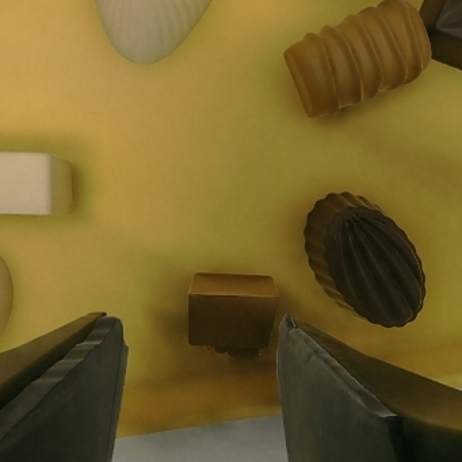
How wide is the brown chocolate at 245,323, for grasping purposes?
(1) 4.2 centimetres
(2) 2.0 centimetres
(2)
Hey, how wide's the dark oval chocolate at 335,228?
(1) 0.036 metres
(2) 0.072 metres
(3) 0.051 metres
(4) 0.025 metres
(1)
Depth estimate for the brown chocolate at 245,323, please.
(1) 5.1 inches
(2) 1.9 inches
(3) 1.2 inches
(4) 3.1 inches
(1)
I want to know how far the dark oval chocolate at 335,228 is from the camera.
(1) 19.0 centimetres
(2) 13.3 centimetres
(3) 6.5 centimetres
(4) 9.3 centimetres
(2)
